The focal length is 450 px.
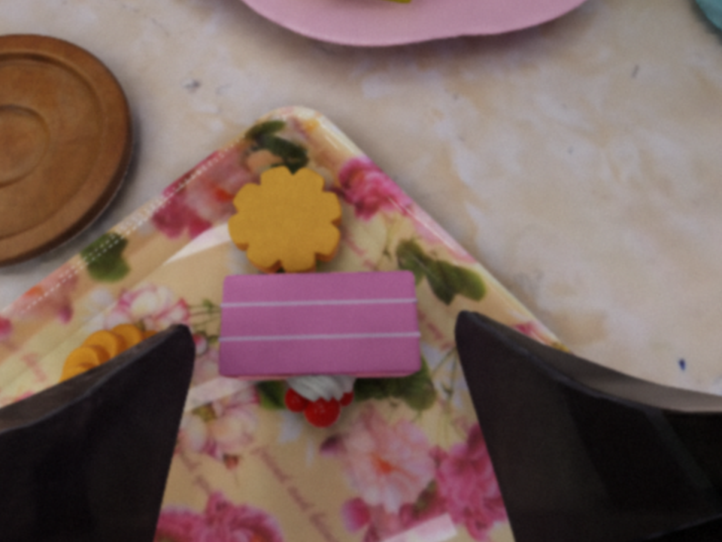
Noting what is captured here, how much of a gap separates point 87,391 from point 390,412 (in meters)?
0.107

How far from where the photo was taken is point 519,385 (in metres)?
0.104

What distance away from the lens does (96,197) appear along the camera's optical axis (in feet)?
0.574

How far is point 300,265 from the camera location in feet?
0.560

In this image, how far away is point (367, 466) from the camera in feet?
0.534

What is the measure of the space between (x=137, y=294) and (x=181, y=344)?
0.055 meters

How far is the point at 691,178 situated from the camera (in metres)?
0.205

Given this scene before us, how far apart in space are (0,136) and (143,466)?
0.167 m

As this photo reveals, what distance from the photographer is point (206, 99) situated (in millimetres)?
204

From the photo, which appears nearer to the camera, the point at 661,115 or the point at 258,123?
the point at 258,123

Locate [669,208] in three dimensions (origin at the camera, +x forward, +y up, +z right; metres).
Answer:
(0.201, 0.027, 0.130)

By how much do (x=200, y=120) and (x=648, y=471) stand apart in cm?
20.0

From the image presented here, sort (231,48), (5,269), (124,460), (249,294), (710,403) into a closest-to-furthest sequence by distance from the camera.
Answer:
(710,403)
(124,460)
(249,294)
(5,269)
(231,48)

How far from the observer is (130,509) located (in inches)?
3.99

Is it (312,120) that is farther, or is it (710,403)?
(312,120)

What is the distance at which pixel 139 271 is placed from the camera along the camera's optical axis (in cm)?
17.4

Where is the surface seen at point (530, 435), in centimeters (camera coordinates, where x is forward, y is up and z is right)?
(10.2, -3.5, 3.6)
